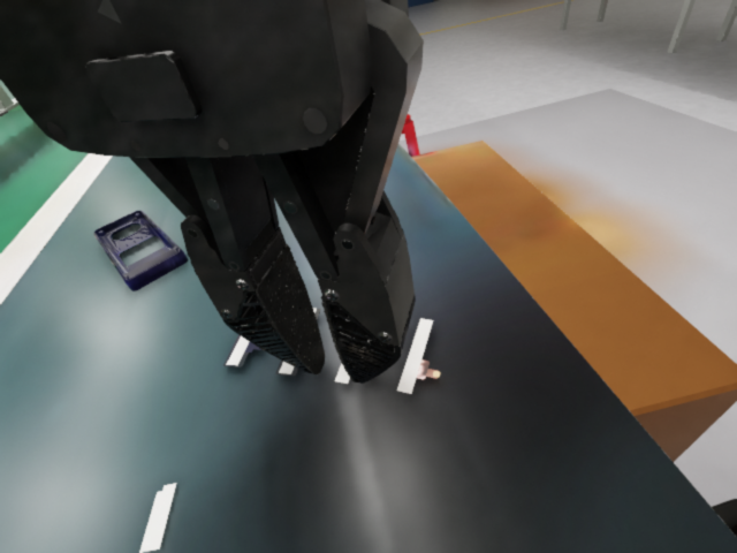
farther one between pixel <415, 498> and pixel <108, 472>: Pixel <108, 472>.
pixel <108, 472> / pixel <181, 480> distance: 37 mm.
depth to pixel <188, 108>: 68 mm.
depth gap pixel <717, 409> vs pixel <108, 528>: 207 mm.
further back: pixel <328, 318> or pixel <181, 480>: Pixel <181, 480>.
